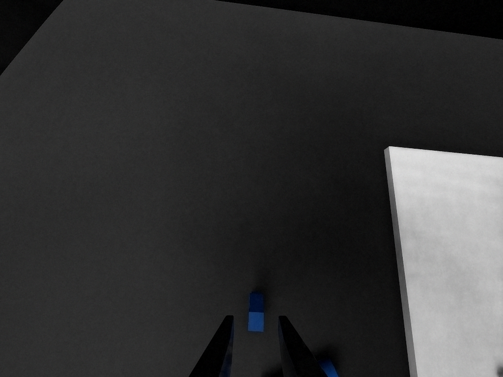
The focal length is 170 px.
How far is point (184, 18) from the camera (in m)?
0.218
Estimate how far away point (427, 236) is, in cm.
13.6
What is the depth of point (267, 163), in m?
0.161
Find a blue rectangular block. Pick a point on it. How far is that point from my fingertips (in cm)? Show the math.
Where the fingertips would meet: pixel (256, 323), depth ≈ 9.4 cm
Blue rectangular block: pixel (257, 319), depth ≈ 10.3 cm
Ahead = object depth − fingertip depth = 10.3 − 9.4 = 0.9 cm
Right of the fingertips ≈ 0.1 cm
Down from the fingertips ≈ 0.5 cm
Straight-line distance = √(ahead² + right² + down²) = √(0.9² + 0.1² + 0.5²) = 1.0 cm
